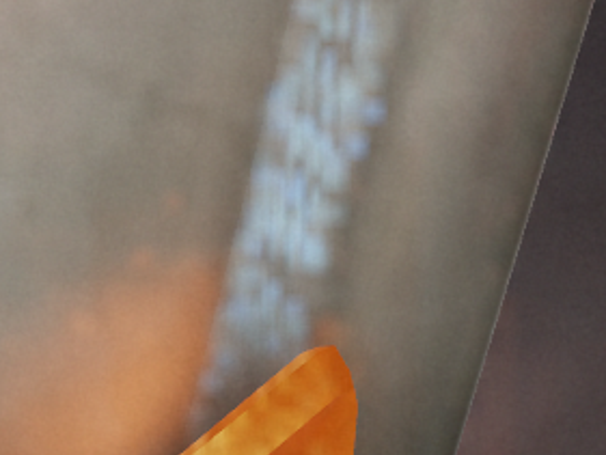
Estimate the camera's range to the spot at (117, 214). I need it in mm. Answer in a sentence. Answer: Along the camera's viewing axis, the spot at (117, 214) is 99 mm out.
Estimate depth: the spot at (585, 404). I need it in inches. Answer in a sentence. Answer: Along the camera's viewing axis, the spot at (585, 404) is 4 in out.
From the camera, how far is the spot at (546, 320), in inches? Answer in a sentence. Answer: From the lens, the spot at (546, 320) is about 4 in away.
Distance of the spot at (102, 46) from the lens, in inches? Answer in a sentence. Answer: Along the camera's viewing axis, the spot at (102, 46) is 4 in out.
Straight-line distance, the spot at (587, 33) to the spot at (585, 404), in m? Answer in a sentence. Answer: A string stretched from the spot at (587, 33) to the spot at (585, 404) would measure 0.03 m.
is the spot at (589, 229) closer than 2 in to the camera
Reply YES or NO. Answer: NO
